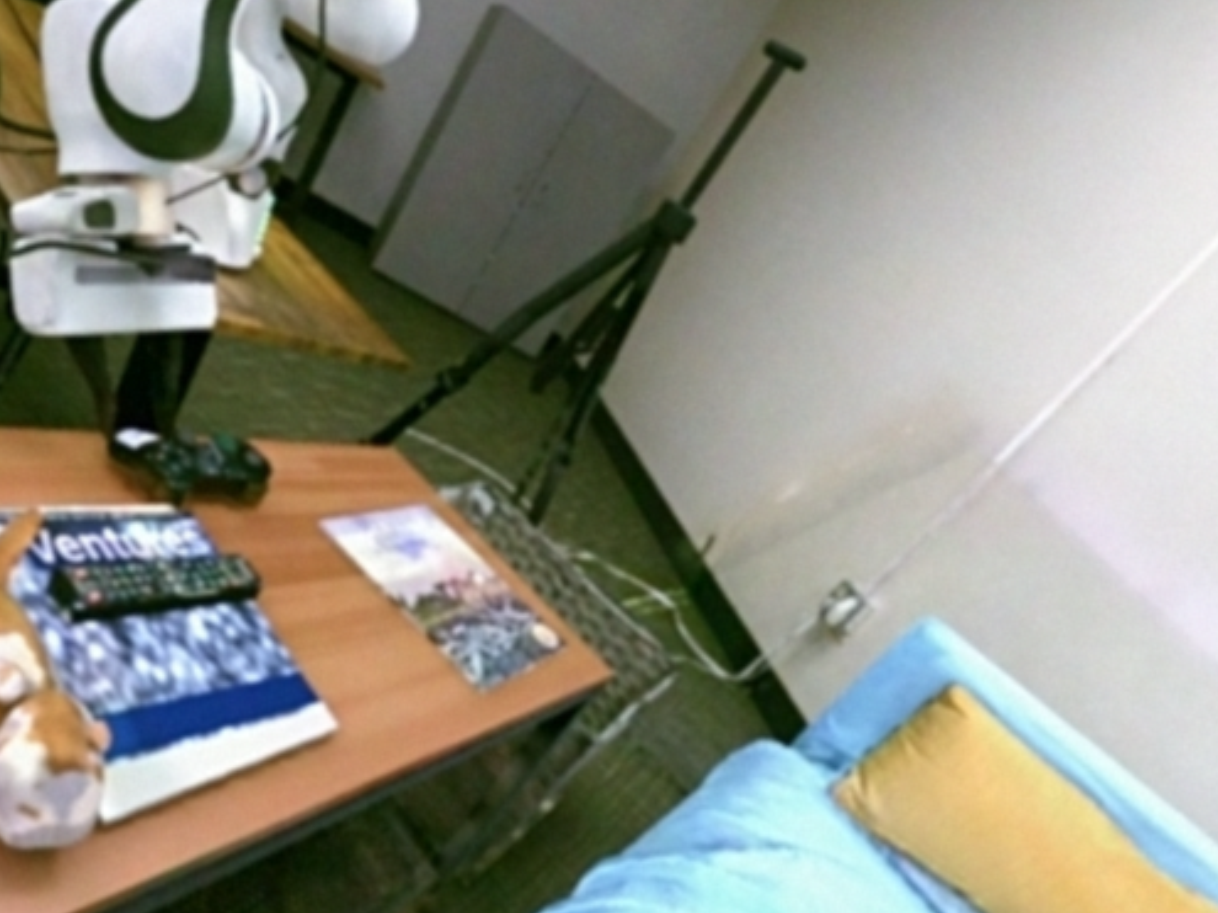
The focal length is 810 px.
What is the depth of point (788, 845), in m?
0.944
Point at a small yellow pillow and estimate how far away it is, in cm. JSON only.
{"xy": [1015, 877], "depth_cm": 96.9}
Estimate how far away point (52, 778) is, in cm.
42.9
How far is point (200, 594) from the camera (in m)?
0.645
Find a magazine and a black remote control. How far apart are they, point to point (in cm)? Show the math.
Magazine: at (404, 567), depth ≈ 89.5 cm
Black remote control: at (180, 577), depth ≈ 64.4 cm
Offset in the image plane ≈ 15.1 cm
Depth offset = 89.5 − 64.4 = 25.1 cm
Distance = √(offset in the image plane² + depth offset²) = √(15.1² + 25.1²) = 29.3 cm
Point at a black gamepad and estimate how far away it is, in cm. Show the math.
Position in the image: (212, 466)
Edges: (123, 466), (272, 472)
Apparent span = √((272 − 123)² + (472 − 466)²) = 149 px
Physical span ≈ 14.1 cm
Depth = focal length × physical span / apparent span = 810 × 14.1 / 149 = 76.7 cm
